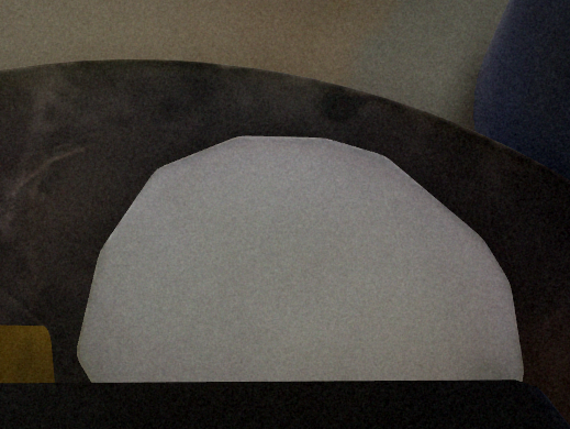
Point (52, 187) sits 147 mm from the camera.
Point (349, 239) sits 100 mm from the camera.
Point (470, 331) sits 95 mm from the camera.
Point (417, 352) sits 93 mm from the camera.
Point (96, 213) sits 144 mm from the camera.
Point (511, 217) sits 144 mm from the camera.
